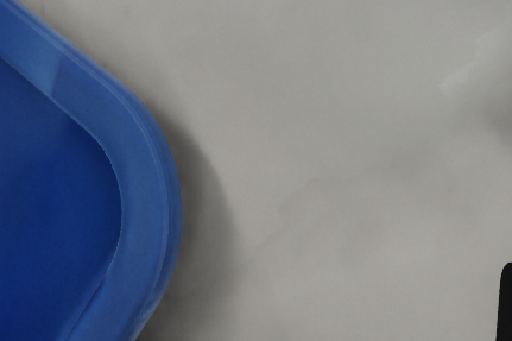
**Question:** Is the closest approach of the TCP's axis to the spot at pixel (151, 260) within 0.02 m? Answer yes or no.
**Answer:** no

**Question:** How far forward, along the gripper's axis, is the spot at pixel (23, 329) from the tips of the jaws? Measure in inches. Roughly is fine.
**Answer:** ~5 in

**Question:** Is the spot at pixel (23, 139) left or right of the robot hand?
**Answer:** left

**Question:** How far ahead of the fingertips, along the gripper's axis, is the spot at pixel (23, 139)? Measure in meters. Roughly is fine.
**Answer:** ~0.15 m

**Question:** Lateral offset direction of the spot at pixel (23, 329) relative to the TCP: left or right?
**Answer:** left

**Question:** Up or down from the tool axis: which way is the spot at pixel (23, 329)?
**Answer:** down

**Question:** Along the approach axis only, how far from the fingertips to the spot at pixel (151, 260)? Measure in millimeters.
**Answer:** ~80 mm

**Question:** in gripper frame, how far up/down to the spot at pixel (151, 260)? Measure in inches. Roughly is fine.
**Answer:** down by 1 in

